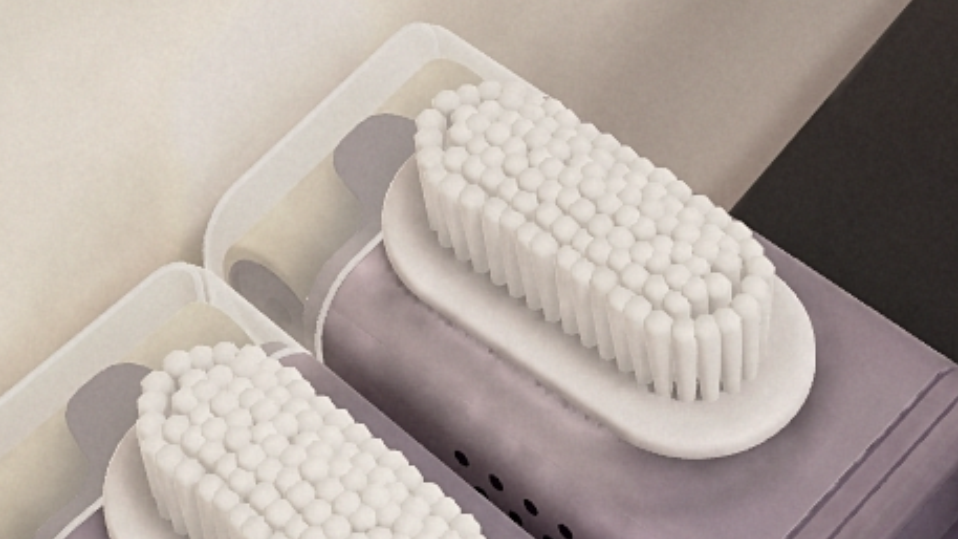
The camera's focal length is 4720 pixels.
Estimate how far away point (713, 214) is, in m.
0.853
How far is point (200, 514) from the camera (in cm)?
82.0
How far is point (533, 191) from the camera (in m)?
0.855
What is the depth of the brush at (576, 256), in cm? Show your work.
Physical span ≈ 8.6 cm
Edge pixels: (415, 145), (798, 410)
Apparent span = √((798 - 415)² + (410 - 145)²) = 466 px
Depth = focal length · physical span / apparent span = 4720 · 8.6 / 466 = 87.1 cm
